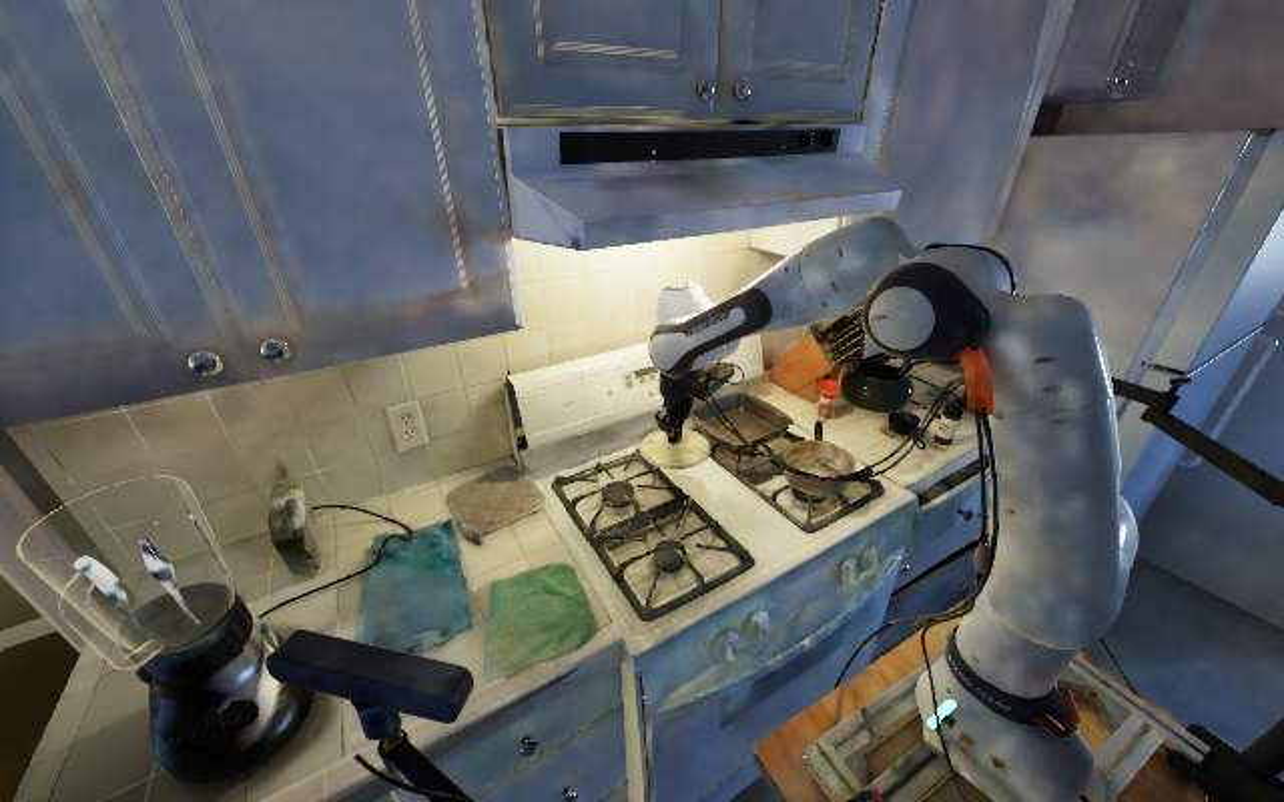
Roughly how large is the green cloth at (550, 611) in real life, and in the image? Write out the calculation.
Actual size ≈ 17.5 cm
Endpoints: (487, 632), (587, 600)
Size in pixels = √((587 − 487)² + (632 − 600)²) = 105 px
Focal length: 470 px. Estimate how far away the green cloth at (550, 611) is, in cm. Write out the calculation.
Distance = focal length × actual size ÷ size in pixels = 470 × 17.5 ÷ 105 = 78.3 cm
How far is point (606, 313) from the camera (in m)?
1.230
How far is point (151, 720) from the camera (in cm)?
61.3
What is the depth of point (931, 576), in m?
1.543
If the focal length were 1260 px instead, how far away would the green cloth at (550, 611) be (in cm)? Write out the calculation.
Distance = focal length × actual size ÷ size in pixels = 1260 × 17.5 ÷ 105 = 210.0 cm
